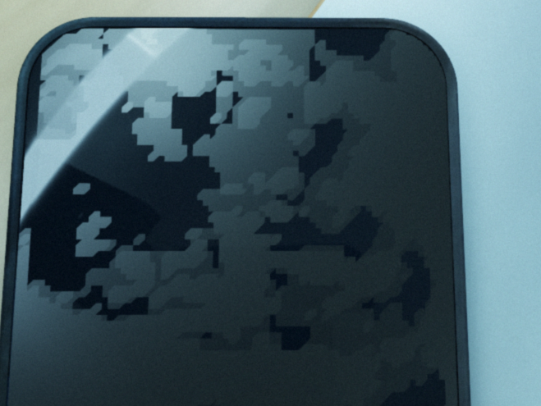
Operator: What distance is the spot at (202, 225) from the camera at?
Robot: 11.2 centimetres
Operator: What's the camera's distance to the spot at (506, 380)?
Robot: 12.2 centimetres
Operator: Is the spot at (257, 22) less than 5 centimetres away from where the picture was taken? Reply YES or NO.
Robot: NO
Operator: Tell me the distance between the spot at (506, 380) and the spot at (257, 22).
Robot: 8.4 centimetres
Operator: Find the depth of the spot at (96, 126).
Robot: 11.5 centimetres
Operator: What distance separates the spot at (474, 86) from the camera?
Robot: 14.3 centimetres
